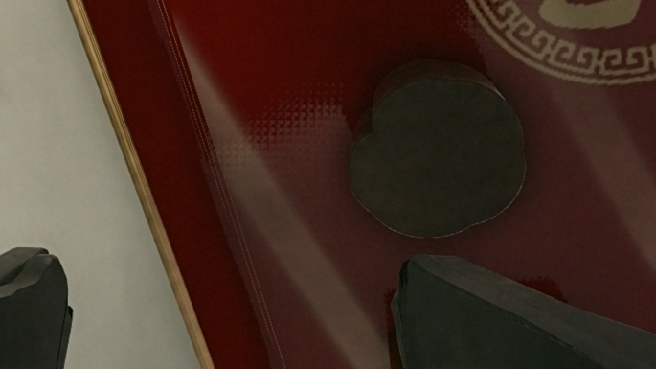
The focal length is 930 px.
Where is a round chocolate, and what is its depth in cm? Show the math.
Position in the image: (452, 161)
Edges: (436, 60), (436, 237)
Size in pixels = 237 − 60 = 177 px
Actual size ≈ 2.9 cm
Distance from the camera = focal length × actual size / size in pixels = 930 × 2.9 / 177 = 15.2 cm
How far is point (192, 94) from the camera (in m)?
0.162
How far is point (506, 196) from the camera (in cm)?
14.8
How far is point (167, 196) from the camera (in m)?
0.154
